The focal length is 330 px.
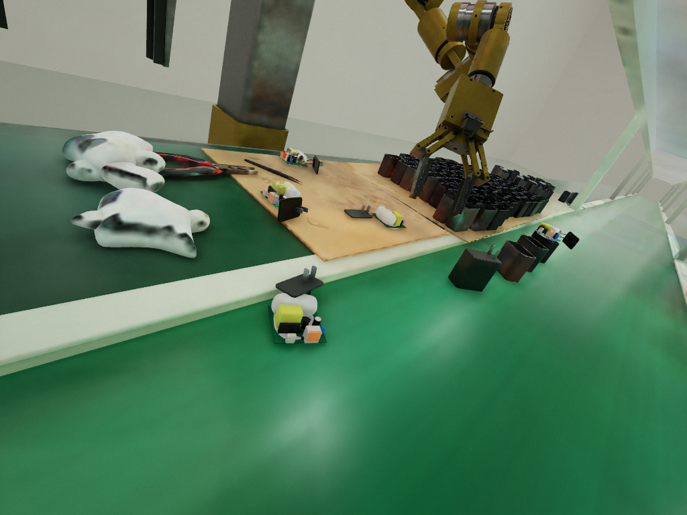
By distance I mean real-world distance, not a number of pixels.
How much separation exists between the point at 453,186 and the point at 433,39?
458 mm

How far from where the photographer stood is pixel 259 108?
0.818m

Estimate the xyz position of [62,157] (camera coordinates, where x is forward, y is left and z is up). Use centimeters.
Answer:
(39.6, 34.3, 12.1)

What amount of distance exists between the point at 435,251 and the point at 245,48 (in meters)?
0.637

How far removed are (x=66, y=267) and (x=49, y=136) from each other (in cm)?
29.4

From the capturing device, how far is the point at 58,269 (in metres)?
0.255

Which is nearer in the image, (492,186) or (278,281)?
(278,281)

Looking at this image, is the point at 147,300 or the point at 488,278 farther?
the point at 488,278

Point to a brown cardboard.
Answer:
[382,182]

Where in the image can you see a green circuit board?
(298, 312)

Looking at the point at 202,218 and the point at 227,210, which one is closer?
the point at 202,218

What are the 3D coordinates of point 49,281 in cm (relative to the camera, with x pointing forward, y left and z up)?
(24.3, 22.0, -1.8)

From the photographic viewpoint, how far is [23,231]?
276 millimetres

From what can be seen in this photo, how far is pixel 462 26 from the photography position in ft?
1.998

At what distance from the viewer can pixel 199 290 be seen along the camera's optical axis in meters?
0.285

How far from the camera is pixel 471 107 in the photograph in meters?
0.551

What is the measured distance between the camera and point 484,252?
0.482 meters

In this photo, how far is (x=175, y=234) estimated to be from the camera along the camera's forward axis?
31.4 cm

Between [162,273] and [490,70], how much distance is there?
0.596 metres
